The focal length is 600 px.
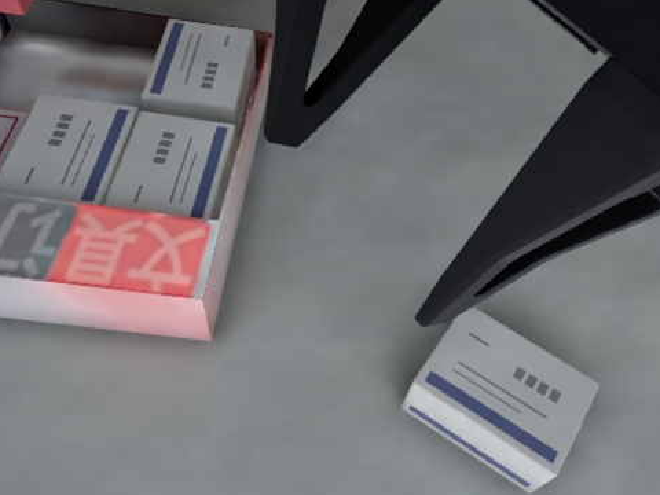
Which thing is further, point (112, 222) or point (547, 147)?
point (112, 222)

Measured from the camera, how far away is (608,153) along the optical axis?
0.101 meters

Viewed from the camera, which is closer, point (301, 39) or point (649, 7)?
point (649, 7)

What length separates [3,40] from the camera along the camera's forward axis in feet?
1.010

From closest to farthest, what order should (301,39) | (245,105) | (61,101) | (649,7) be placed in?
(649,7)
(301,39)
(61,101)
(245,105)

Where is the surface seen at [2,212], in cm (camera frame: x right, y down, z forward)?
(-11.1, -1.1, 21.4)

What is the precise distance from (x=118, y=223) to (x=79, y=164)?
0.036 m

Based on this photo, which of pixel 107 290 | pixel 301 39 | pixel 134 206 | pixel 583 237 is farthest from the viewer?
pixel 134 206

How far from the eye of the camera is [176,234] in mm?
214

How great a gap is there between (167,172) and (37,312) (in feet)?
0.224

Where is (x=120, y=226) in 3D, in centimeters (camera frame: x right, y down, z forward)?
(-7.2, -0.7, 21.4)

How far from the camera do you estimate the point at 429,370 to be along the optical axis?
0.646ft

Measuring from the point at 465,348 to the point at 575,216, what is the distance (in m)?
0.101

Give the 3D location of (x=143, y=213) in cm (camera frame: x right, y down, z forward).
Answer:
(-6.5, -1.1, 21.8)

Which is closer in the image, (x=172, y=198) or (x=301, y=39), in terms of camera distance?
(x=301, y=39)

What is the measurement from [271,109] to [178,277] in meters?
0.065

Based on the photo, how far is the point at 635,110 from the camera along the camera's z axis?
9.6 cm

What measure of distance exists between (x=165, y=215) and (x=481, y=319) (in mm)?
118

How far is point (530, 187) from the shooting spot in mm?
115

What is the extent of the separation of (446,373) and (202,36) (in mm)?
188

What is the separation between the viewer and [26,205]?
0.709ft

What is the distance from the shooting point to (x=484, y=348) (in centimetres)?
20.3

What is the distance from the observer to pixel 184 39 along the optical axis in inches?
11.06
